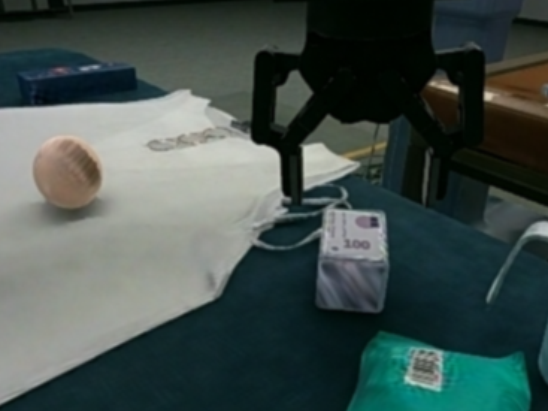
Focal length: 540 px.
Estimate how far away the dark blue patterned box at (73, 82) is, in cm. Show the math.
Physical size ≈ 16.3 cm
Endpoints: (19, 89), (135, 76)
Size in the image = √((135 - 19)² + (89 - 76)²) = 117 px
Distance = focal length · physical size / size in the image = 540 · 16.3 / 117 = 75.2 cm
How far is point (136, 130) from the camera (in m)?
0.679
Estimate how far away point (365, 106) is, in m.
0.337
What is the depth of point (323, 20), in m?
0.299
